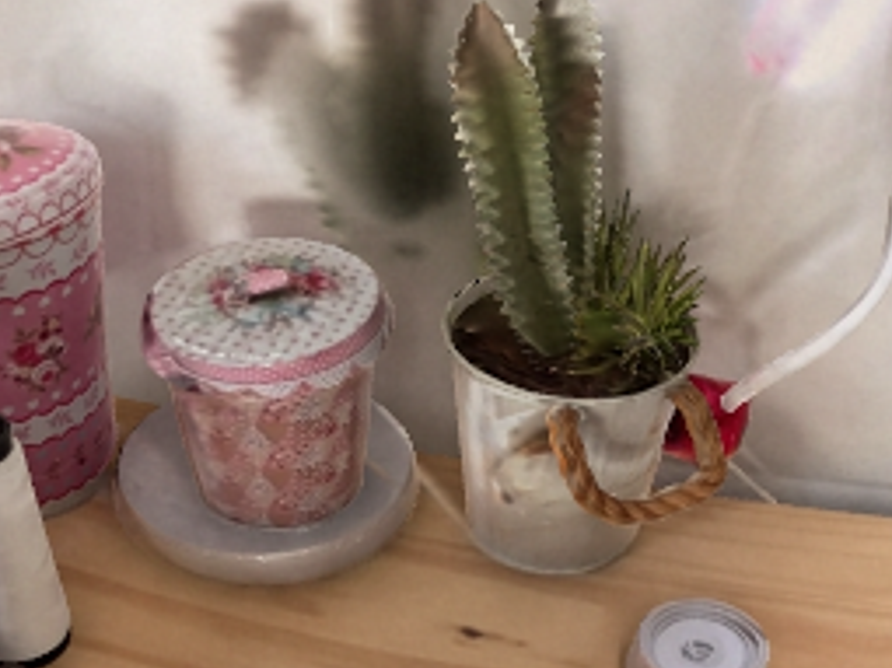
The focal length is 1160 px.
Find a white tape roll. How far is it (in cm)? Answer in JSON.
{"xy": [683, 641], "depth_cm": 46.3}
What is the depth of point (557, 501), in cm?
50.7
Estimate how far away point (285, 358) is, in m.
0.49
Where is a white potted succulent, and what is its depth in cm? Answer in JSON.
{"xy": [557, 431], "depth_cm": 45.8}
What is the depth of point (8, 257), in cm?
51.3
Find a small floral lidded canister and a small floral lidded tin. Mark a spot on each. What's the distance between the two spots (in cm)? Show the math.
Small floral lidded canister: pixel (267, 306), depth ≈ 51.8 cm
Small floral lidded tin: pixel (246, 456), depth ≈ 51.2 cm
Gap across the image ≈ 6.8 cm
Depth gap = 51.8 − 51.2 = 0.6 cm
Total distance = √(gap across the image² + depth gap²) = √(6.8² + 0.6²) = 6.8 cm
